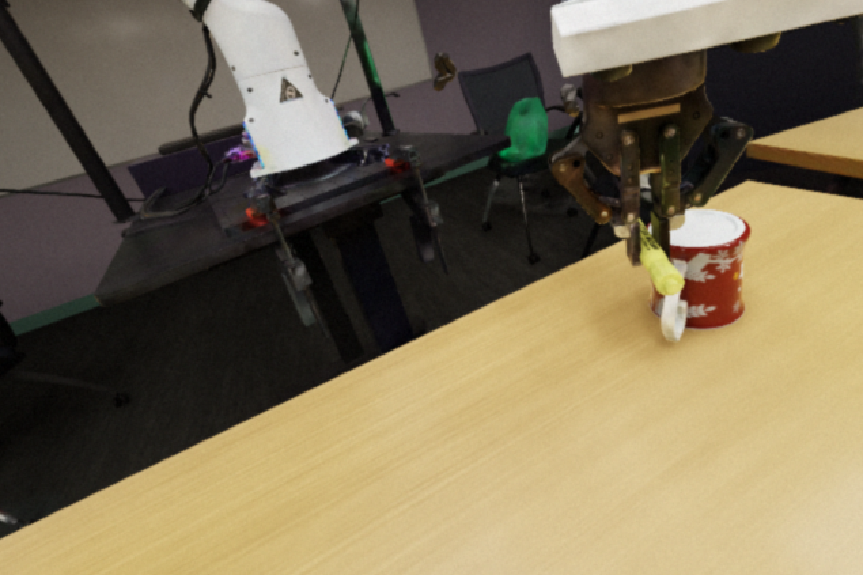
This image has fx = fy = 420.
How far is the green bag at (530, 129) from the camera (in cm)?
233.0
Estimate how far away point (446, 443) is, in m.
0.361
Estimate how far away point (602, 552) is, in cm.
26.2
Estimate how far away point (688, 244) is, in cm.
38.5
